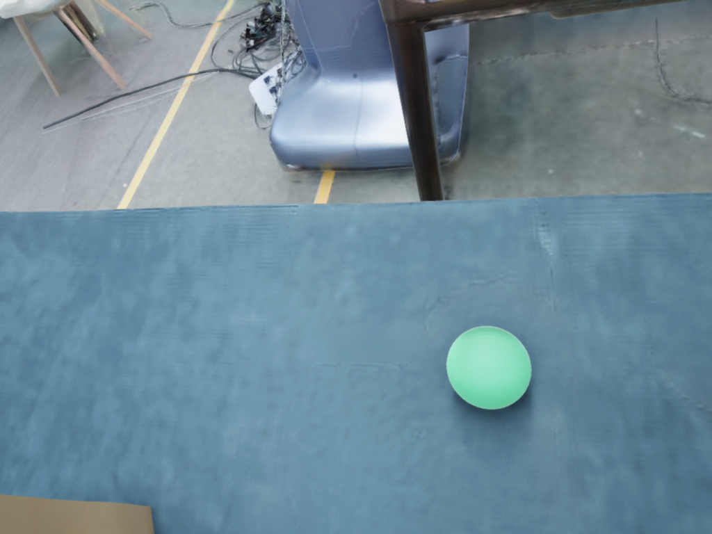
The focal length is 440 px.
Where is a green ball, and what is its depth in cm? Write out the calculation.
Location: (473, 368)
Edges: (460, 396), (517, 339)
Size in pixels = sqrt((517 - 460)^2 + (396 - 339)^2) = 81 px
Physical size ≈ 5.6 cm
Depth = focal length * physical size / size in pixels = 440 * 5.6 / 81 = 30.4 cm
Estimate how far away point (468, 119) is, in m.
1.485
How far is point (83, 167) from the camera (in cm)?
188.3
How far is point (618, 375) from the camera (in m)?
0.327
